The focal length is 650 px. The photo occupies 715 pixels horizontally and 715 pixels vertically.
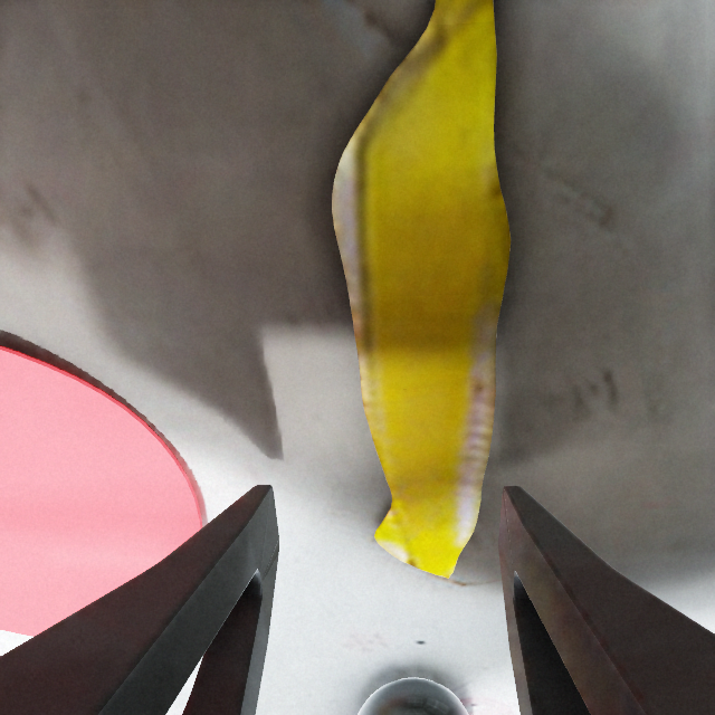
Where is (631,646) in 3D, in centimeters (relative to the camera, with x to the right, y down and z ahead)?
(2.5, 2.7, 6.0)

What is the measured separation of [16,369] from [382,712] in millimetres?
120

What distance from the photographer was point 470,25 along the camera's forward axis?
0.245 feet

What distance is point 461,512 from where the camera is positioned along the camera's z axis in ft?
0.416

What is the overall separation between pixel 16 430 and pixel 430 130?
3.69 inches

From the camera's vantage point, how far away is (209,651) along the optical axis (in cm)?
9.8

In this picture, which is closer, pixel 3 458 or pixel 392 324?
pixel 392 324

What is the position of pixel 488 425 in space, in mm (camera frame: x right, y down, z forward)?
(23, 12, 112)

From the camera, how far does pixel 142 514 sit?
0.436ft

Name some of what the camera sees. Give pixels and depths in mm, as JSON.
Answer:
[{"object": "yellow fabric strip", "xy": [429, 218], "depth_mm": 89}]

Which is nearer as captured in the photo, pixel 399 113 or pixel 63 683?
pixel 63 683

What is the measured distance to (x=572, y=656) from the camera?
7.1cm

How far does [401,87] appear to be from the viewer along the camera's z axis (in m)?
0.079

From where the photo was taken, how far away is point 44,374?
11.2 centimetres

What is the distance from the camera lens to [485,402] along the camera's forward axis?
10.9 cm

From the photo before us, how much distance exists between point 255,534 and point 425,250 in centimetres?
4.9

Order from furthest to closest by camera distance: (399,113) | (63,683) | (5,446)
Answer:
(5,446)
(399,113)
(63,683)

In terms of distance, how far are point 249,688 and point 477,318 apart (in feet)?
0.212
